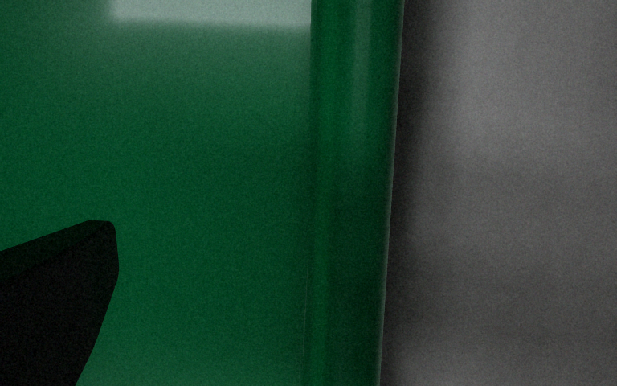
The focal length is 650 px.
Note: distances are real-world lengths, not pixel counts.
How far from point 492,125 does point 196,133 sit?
75 mm

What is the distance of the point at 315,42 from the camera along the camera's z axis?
15.7 cm

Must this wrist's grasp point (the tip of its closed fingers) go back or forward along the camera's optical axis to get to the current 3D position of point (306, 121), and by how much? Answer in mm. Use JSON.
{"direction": "forward", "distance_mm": 53}

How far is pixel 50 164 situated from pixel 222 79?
58mm

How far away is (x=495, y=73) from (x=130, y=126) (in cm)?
9.4

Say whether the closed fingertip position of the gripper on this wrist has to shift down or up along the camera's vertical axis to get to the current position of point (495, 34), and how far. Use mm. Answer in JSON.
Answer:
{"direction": "up", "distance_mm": 48}

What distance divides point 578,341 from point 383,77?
8.6 centimetres

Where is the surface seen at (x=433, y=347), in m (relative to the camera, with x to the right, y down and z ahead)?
(0.033, 0.041, 0.174)

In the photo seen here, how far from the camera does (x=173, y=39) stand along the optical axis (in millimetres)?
166

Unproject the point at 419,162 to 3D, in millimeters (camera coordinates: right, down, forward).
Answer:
(28, -8, 163)

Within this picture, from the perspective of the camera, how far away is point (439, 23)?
0.505 ft

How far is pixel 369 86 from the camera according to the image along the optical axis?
0.438 ft

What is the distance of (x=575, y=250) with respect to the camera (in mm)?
159

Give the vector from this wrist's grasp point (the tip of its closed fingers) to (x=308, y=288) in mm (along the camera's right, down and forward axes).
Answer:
(-11, 13, 63)

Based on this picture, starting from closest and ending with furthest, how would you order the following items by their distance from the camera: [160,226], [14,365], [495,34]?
[14,365], [495,34], [160,226]

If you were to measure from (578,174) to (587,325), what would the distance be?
0.126 ft

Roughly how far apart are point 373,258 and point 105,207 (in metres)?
0.08

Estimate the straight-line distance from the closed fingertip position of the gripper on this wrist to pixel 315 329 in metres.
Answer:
0.06

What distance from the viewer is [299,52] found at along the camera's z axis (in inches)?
6.24

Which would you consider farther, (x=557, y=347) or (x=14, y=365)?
(x=557, y=347)

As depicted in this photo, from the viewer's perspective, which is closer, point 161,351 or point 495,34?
point 495,34

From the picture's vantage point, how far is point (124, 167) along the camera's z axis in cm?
17.8

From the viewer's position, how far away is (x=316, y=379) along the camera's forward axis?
0.539 feet

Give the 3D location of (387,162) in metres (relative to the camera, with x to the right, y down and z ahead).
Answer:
(0.017, -0.006, 0.139)

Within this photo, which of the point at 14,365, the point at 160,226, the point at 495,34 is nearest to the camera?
the point at 14,365

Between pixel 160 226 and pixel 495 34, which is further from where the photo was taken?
pixel 160 226

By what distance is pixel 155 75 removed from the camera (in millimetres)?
169
